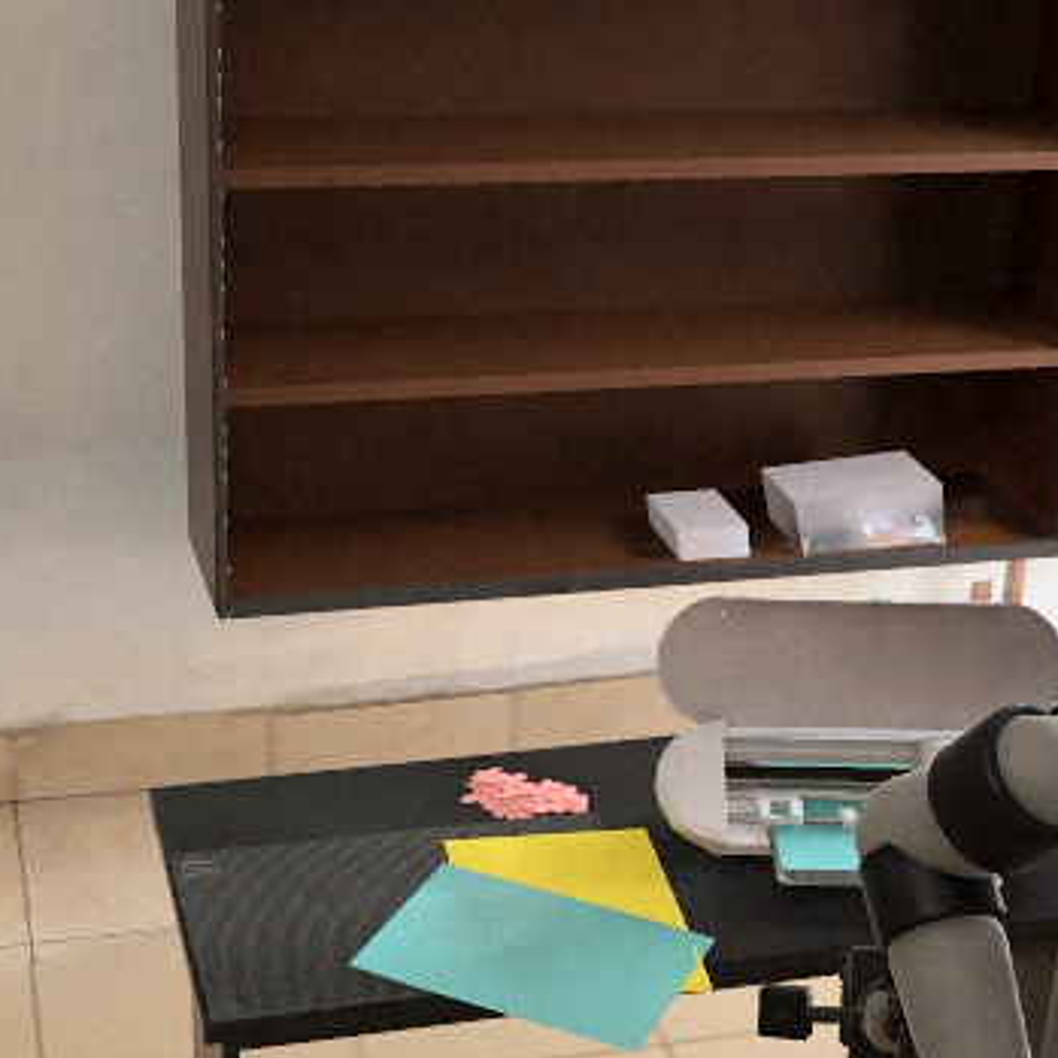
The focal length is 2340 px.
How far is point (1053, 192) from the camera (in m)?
3.802
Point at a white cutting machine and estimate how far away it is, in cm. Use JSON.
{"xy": [898, 653], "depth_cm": 244.6}
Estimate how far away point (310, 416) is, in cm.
372.9
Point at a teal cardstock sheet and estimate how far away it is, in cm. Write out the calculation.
Pixel: (616, 959)
Endpoints: (397, 912), (675, 995)
Apparent size = sqrt((675 - 397)^2 + (995 - 912)^2) = 290 px
Real size: about 29.1 cm
Depth = focal length * real size / apparent size = 2340 * 29.1 / 290 = 234.8 cm
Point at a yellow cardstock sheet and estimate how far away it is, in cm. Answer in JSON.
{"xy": [577, 871], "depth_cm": 237.2}
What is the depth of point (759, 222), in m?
3.805
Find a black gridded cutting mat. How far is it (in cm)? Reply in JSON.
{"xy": [268, 923], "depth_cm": 226.2}
